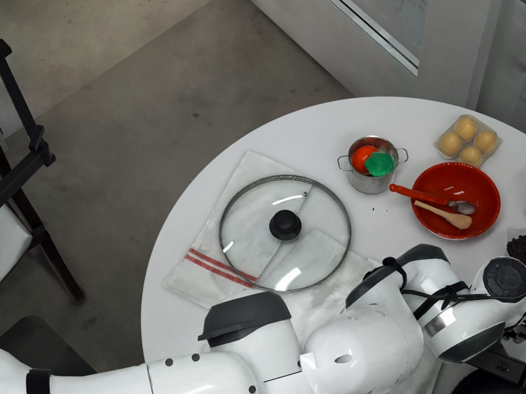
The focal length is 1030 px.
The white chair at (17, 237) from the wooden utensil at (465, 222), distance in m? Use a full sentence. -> The Euclidean distance from the white chair at (17, 237) to the wooden utensil at (465, 222) measures 0.98 m.
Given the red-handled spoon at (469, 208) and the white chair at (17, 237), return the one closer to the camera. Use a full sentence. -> Between the red-handled spoon at (469, 208) and the white chair at (17, 237), the one that comes first in depth is the red-handled spoon.
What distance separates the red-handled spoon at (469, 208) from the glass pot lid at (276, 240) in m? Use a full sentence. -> Going straight from the red-handled spoon at (469, 208) to the glass pot lid at (276, 240) covers 0.37 m.
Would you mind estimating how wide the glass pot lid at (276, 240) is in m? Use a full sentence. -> The real-world width of the glass pot lid at (276, 240) is close to 0.25 m.
